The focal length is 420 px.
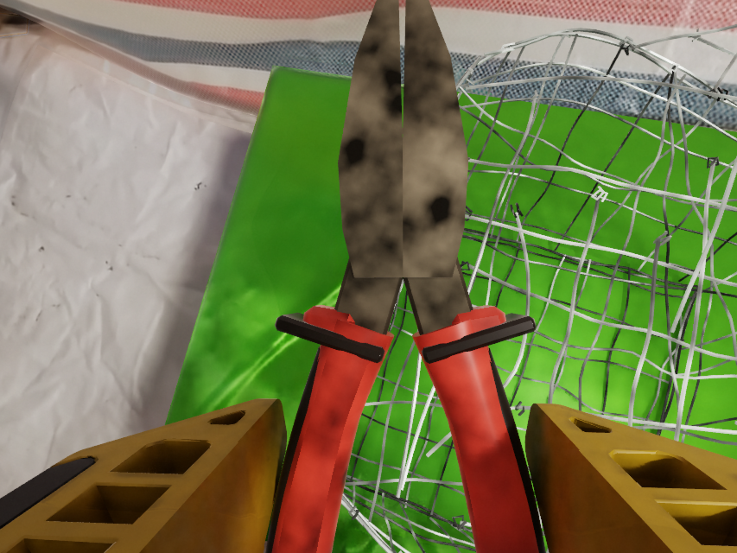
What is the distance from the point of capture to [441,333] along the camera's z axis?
0.083 m

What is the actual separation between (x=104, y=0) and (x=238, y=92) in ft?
0.750

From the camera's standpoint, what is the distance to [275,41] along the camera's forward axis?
68.6cm

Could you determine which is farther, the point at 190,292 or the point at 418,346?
the point at 190,292

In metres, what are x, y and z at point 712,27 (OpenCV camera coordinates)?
(0.448, -0.324, 0.532)

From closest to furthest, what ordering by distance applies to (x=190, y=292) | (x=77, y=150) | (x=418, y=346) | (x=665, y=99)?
(x=418, y=346), (x=665, y=99), (x=190, y=292), (x=77, y=150)

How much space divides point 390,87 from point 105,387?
0.967m

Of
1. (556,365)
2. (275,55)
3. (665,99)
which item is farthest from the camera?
(275,55)

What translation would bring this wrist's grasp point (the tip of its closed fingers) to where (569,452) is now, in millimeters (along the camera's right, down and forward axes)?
(26, -2, -23)

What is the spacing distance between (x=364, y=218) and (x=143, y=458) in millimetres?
58

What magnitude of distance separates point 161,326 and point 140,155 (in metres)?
0.367

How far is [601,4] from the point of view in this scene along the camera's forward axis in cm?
57.2

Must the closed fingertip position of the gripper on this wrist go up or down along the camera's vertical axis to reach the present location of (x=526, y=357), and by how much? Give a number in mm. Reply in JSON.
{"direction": "down", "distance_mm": 35}

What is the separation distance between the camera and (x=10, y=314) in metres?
0.892

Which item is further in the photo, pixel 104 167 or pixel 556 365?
pixel 104 167

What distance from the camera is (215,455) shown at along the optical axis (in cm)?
6.7

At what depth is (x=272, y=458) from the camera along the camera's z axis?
0.088m

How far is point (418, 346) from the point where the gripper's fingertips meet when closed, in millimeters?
19

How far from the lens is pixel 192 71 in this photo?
30.17 inches

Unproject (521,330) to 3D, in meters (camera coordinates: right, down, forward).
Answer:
(0.030, 0.011, 0.081)

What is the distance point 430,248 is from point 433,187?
0.041 feet

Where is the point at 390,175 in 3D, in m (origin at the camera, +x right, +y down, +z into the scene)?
(0.005, -0.021, 0.086)

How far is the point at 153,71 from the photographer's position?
81.1cm

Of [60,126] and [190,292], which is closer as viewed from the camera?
[190,292]

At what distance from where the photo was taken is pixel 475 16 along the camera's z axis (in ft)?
2.057

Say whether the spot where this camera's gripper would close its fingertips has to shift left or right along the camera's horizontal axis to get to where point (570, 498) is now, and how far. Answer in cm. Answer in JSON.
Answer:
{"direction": "right", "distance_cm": 2.6}
